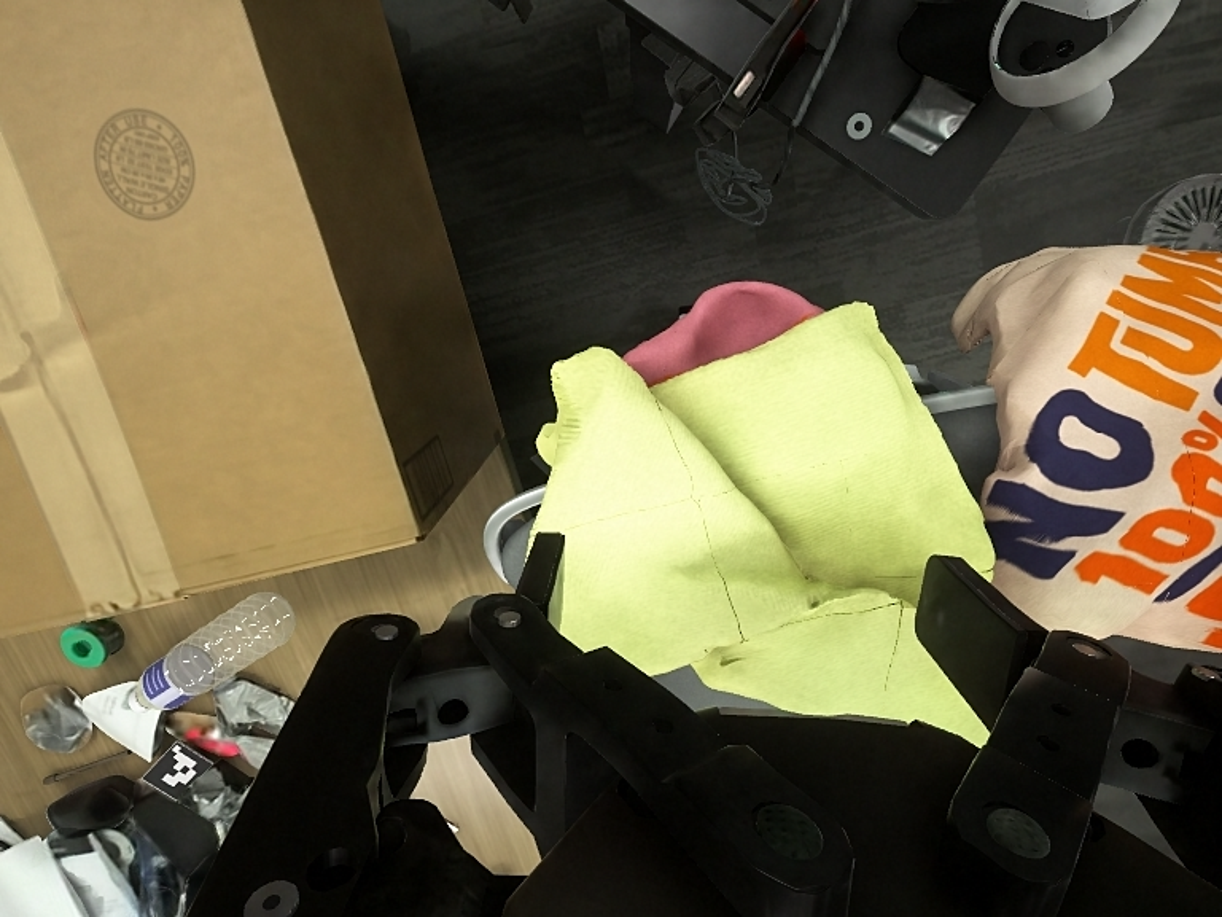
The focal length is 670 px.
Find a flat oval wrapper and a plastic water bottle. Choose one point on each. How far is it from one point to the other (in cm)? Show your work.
Flat oval wrapper: at (62, 714), depth ≈ 74.2 cm
Plastic water bottle: at (247, 640), depth ≈ 64.8 cm
Gap across the image ≈ 27.8 cm
Depth gap = 74.2 − 64.8 = 9.4 cm
Distance = √(gap across the image² + depth gap²) = √(27.8² + 9.4²) = 29.3 cm
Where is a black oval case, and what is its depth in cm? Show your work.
Location: (91, 798)
Opposite edges: (52, 802), (132, 802)
Apparent size = 132 − 52 = 80 px
Actual size ≈ 9.0 cm
Depth = focal length × actual size / apparent size = 670 × 9.0 / 80 = 75.4 cm
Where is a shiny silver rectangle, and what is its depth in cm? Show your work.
Location: (926, 107)
Opposite edges: (907, 97), (954, 131)
Apparent size = √((954 − 907)² + (131 − 97)²) = 58 px
Actual size ≈ 4.5 cm
Depth = focal length × actual size / apparent size = 670 × 4.5 / 58 = 52.0 cm
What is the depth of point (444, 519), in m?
0.669
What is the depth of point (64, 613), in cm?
41.4
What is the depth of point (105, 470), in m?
0.386
